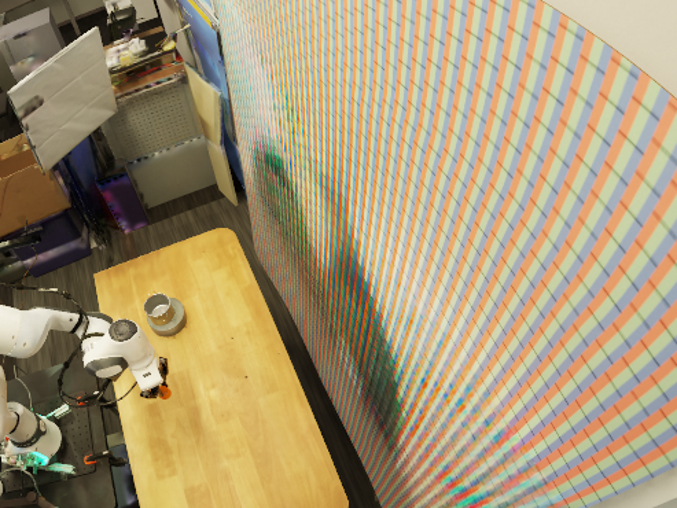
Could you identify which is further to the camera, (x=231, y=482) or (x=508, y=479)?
(x=231, y=482)

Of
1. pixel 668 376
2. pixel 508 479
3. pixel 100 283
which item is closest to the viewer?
pixel 668 376

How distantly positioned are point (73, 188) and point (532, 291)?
8.525 feet

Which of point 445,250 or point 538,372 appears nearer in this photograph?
point 538,372

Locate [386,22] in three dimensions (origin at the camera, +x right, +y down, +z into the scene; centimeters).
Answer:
(10.4, -41.2, 82.7)

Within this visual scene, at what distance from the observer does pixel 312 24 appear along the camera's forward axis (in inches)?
43.50

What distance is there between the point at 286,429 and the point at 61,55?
1855mm

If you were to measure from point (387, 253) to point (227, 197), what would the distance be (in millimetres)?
2110

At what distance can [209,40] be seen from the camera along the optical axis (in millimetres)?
2307

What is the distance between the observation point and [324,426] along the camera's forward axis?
2181mm

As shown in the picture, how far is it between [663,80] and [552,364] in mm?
428

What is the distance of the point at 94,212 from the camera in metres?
2.722

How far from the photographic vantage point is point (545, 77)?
0.550m

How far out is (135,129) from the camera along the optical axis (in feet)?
8.536

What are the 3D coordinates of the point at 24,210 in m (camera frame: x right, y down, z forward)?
(-1.689, -0.279, 2.300)

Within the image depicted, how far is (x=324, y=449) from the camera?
4.601 ft

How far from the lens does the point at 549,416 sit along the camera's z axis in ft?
2.366

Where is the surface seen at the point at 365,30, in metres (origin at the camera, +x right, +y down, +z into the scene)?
(0.072, -0.431, 0.902)

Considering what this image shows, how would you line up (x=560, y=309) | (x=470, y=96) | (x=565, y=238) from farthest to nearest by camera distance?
(x=470, y=96) > (x=560, y=309) > (x=565, y=238)

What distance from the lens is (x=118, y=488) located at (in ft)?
6.088

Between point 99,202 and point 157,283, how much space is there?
1246mm

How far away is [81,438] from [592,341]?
1491mm

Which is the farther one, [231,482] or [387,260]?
[231,482]
